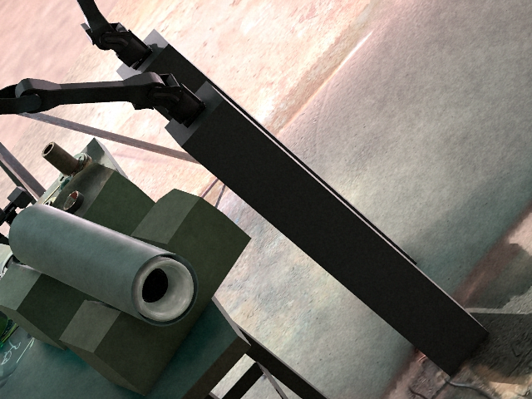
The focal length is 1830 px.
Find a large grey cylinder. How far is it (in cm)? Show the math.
Position in the image: (120, 258)
Edges: (89, 294), (117, 231)
Apparent size = √((117 − 89)² + (294 − 231)²) = 69 px
Real size ≈ 12.9 cm
Distance from the camera = focal length × real size / apparent size = 1830 × 12.9 / 69 = 342.1 cm
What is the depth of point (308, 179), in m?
4.063
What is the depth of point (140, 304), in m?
3.209
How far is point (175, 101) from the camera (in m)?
3.925
